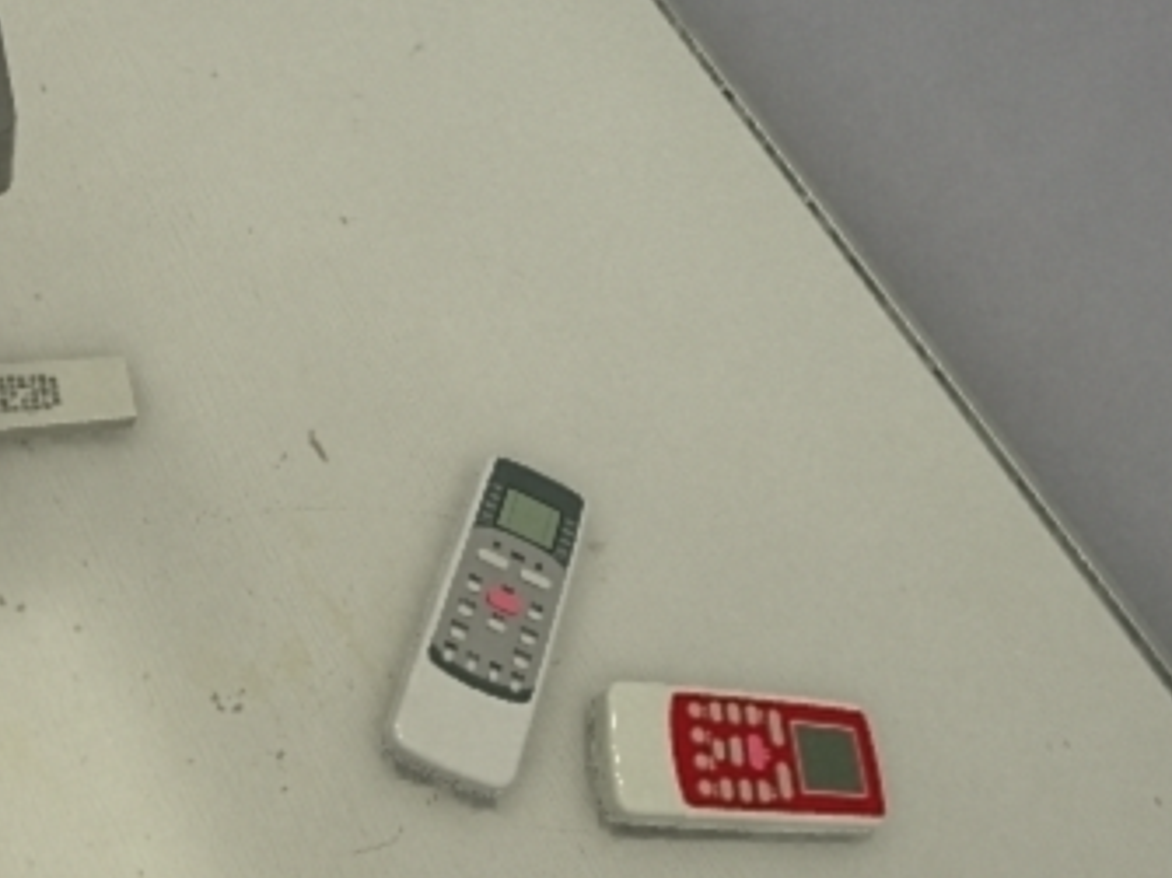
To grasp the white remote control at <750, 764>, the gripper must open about five centimetres.
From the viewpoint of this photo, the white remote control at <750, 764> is forty-four centimetres away.
